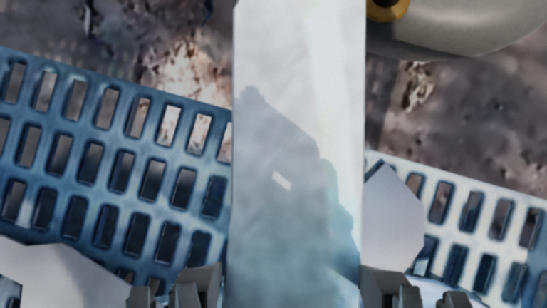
**Quick sanity check: the blue metal grate at 80,135 more than 600 millimetres out from the camera?**
nope

**Tell me the distance between the blue metal grate at 80,135 and point 315,99. (Unit: mm) Leave out the unit.**
165

**how far away is point 236,29 from the camera in this shot
(Unit: mm) Leave out the unit.**
227

**Point 3,70 or point 306,257: which one is nearer the camera?**
point 306,257

**Please report the distance between the lens and point 184,286. (Unit: mm) Leave out the unit.**
149

**If I'm looking through this camera, how far away is point 315,99 (mm)? Leave out the unit.**
226

**What's the depth to point 325,146 (mm)? Leave out the unit.**
226

